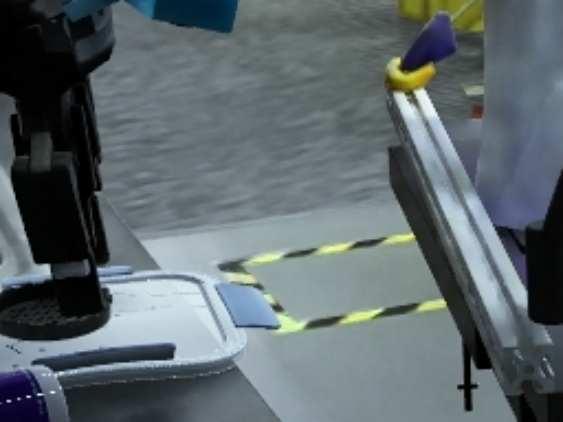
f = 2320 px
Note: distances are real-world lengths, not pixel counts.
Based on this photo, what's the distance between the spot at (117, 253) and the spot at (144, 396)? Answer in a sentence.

As the crow flies, the spot at (117, 253) to the spot at (144, 396) is 0.29 meters.

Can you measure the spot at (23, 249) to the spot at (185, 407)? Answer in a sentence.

Going straight from the spot at (23, 249) to the spot at (185, 407) covers 0.34 meters.

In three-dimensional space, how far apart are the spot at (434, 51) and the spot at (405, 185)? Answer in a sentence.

The spot at (434, 51) and the spot at (405, 185) sit about 0.19 meters from each other.

